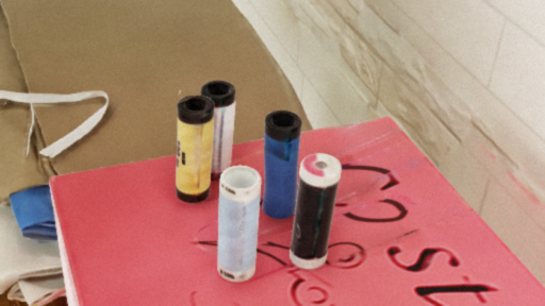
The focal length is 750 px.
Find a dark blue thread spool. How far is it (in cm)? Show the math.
Position in the image: (281, 188)
Edge pixels: (264, 164), (298, 165)
Span in the image = √((298 - 264)² + (165 - 164)²) = 34 px
True span ≈ 1.7 cm
Depth = focal length × true span / span in the image = 750 × 1.7 / 34 = 37.5 cm
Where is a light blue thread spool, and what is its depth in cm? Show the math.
Position in the image: (236, 204)
Edge pixels: (218, 222), (258, 224)
Span in the image = √((258 - 218)² + (224 - 222)²) = 40 px
True span ≈ 1.8 cm
Depth = focal length × true span / span in the image = 750 × 1.8 / 40 = 33.8 cm
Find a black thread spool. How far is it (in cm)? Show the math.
Position in the image: (318, 192)
Edge pixels: (294, 208), (333, 213)
Span in the image = √((333 - 294)² + (213 - 208)²) = 39 px
True span ≈ 1.8 cm
Depth = focal length × true span / span in the image = 750 × 1.8 / 39 = 34.6 cm
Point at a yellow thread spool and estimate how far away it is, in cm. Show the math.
Position in the image: (198, 179)
Edge pixels: (194, 202), (196, 94)
Span in the image = √((196 - 194)² + (202 - 94)²) = 108 px
True span ≈ 5.9 cm
Depth = focal length × true span / span in the image = 750 × 5.9 / 108 = 41.0 cm
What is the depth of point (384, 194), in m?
0.416
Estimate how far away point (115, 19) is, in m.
0.677
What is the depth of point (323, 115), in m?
0.835
